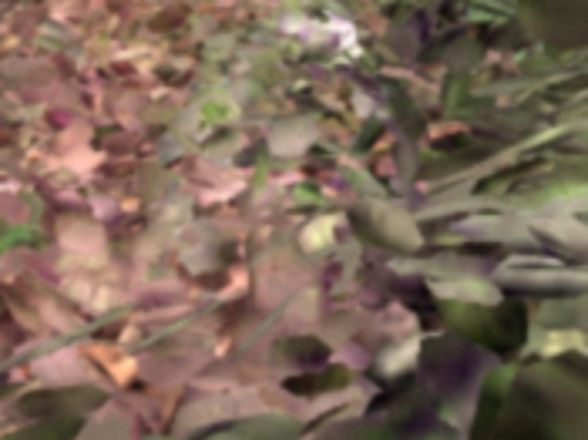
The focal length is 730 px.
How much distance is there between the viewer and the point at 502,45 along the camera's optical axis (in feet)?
0.44

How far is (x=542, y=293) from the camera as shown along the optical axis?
95 millimetres

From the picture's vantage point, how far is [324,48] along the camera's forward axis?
14.3cm

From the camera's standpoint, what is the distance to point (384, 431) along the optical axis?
0.344 ft

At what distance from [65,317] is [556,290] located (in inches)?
3.19

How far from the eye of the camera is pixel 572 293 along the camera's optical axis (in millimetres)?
94

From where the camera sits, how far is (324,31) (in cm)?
14.4

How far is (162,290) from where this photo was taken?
145 millimetres

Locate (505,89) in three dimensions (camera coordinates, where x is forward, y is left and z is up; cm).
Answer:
(9.6, -2.8, 1.8)

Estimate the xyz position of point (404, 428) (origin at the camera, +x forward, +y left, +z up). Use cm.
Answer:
(10.3, -1.5, -2.7)

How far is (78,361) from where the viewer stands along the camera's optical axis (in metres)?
0.13

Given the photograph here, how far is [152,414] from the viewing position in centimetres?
14.4

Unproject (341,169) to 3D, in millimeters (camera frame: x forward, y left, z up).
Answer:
(135, -9, 10)
